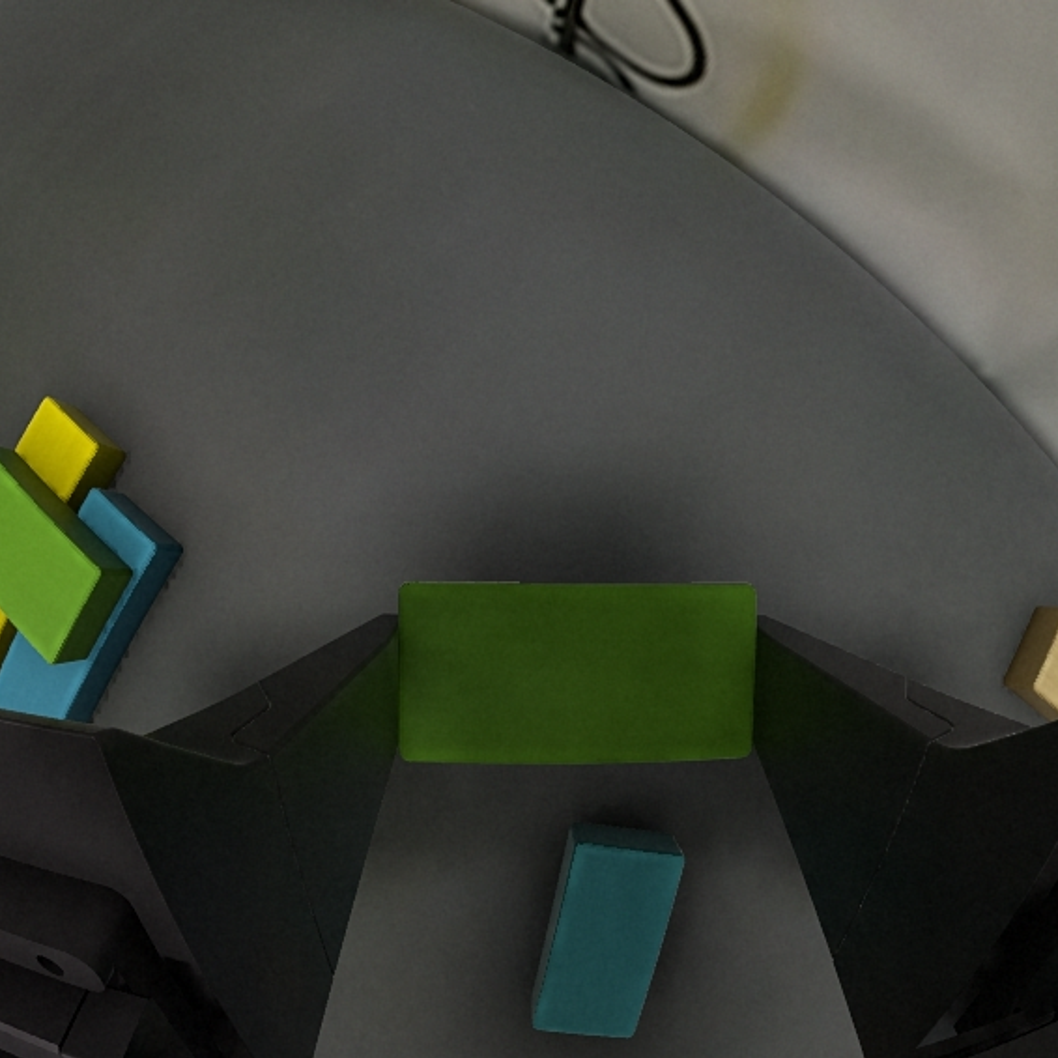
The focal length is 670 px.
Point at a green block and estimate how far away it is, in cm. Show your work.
Position in the image: (481, 653)
Edge pixels: (398, 672), (755, 672)
Size in pixels = 755 - 398 = 357 px
Actual size ≈ 5.5 cm
Depth = focal length × actual size / size in pixels = 670 × 5.5 / 357 = 10.3 cm
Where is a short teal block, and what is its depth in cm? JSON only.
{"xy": [632, 888], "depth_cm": 13.8}
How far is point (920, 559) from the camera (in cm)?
16.0
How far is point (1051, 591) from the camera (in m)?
0.16
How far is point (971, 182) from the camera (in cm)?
12.6
